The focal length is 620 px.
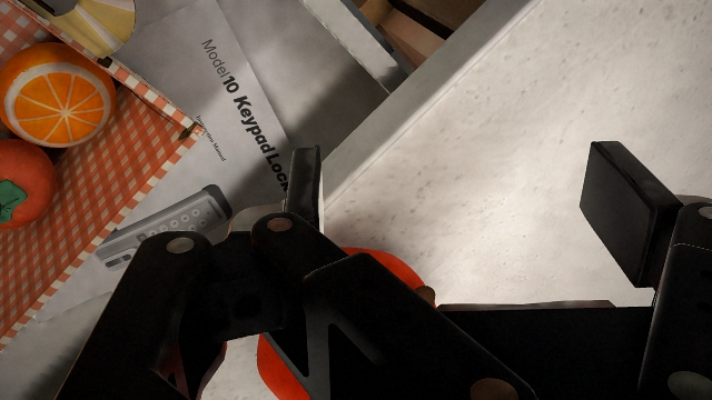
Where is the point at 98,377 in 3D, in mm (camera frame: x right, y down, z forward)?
(-35, 24, 85)

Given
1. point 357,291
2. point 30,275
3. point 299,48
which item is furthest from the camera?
point 299,48

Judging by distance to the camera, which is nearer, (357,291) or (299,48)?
(357,291)

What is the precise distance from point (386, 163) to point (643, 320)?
0.176 metres

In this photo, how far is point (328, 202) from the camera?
0.270 metres

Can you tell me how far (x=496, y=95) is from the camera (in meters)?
0.268

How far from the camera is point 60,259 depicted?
316mm

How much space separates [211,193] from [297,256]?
319mm

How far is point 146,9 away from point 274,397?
231mm

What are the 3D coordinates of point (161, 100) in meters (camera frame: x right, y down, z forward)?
(-0.089, -0.046, 0.284)

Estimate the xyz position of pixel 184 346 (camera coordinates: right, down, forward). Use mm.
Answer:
(-33, 28, 120)

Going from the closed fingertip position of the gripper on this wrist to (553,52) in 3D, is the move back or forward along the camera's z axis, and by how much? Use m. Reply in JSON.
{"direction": "forward", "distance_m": 0.092}

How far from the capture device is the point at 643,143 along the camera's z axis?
0.305m

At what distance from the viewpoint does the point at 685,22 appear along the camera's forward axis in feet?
0.912

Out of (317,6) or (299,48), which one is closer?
(317,6)

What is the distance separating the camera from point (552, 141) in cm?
28.9

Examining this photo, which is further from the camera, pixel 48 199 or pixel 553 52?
pixel 48 199

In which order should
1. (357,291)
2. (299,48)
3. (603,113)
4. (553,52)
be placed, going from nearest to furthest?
1. (357,291)
2. (553,52)
3. (603,113)
4. (299,48)

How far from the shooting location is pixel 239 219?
13.3 cm

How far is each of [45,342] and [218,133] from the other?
20.4 centimetres

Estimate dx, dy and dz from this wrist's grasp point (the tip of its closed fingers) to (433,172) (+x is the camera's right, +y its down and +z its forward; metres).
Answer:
(0.009, -0.002, 0.104)

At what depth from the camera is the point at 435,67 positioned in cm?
27.3

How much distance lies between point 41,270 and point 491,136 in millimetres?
238

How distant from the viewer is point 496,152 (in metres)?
0.283

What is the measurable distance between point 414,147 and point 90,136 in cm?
18.9

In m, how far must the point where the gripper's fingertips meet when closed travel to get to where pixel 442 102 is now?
0.094

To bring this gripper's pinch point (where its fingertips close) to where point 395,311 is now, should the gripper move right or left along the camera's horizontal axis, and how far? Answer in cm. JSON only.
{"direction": "left", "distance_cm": 2.0}
